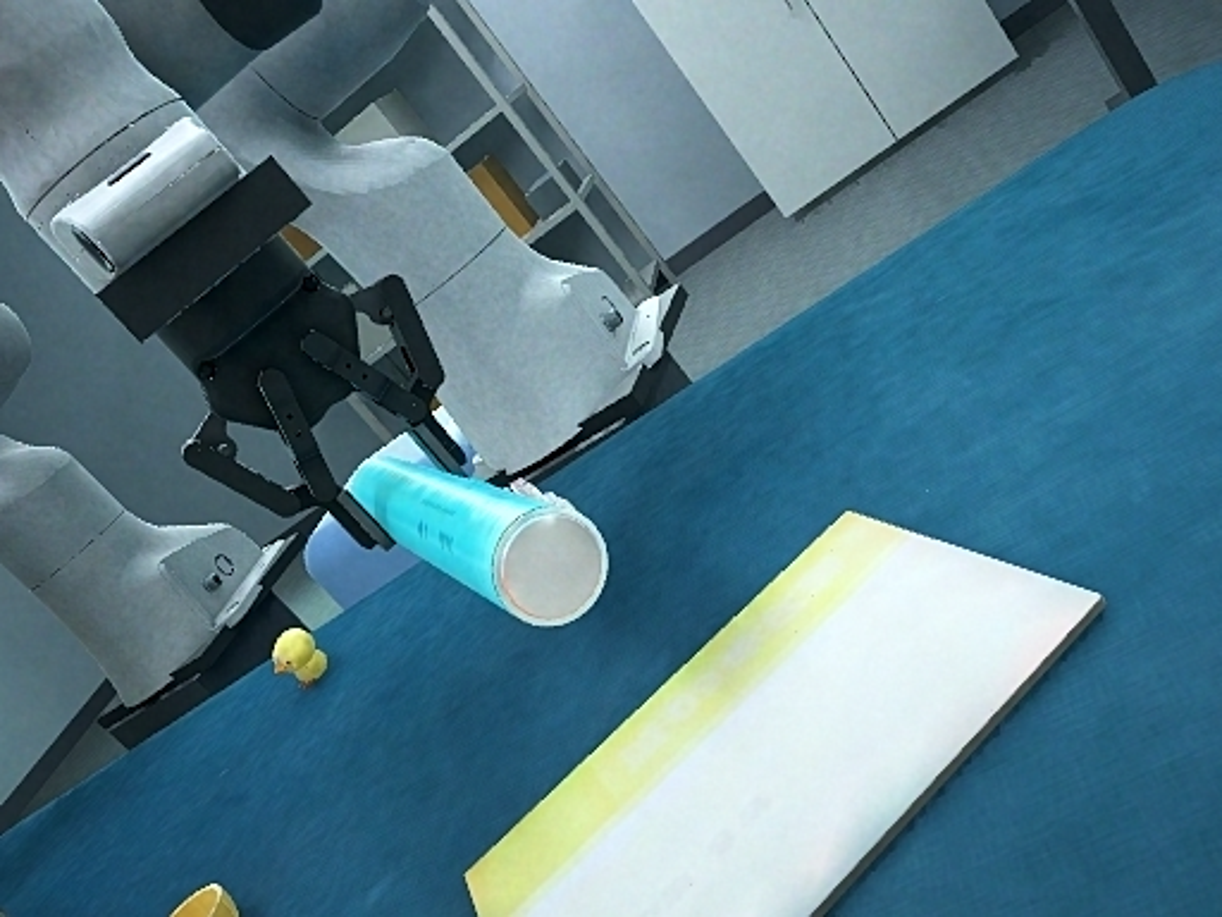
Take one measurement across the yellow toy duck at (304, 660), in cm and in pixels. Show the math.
Actual size ≈ 3.6 cm
Endpoints: (277, 644), (322, 670)
Size in the image = √((322 − 277)² + (670 − 644)²) = 52 px
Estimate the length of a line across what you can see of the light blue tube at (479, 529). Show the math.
Actual size ≈ 4.1 cm
Endpoints: (451, 576), (506, 487)
Size in the image = √((506 − 451)² + (576 − 487)²) = 105 px
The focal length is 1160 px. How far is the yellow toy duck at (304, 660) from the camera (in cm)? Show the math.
Distance = focal length × actual size ÷ size in the image = 1160 × 3.6 ÷ 52 = 80.3 cm
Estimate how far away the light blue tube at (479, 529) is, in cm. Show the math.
Distance = focal length × actual size ÷ size in the image = 1160 × 4.1 ÷ 105 = 45.3 cm
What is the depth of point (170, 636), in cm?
106.4
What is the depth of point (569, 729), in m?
0.49
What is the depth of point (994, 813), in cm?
30.4
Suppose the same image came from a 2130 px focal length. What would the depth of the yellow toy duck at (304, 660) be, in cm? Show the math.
Distance = focal length × actual size ÷ size in the image = 2130 × 3.6 ÷ 52 = 147.5 cm
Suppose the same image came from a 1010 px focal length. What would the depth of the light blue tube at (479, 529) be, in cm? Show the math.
Distance = focal length × actual size ÷ size in the image = 1010 × 4.1 ÷ 105 = 39.4 cm
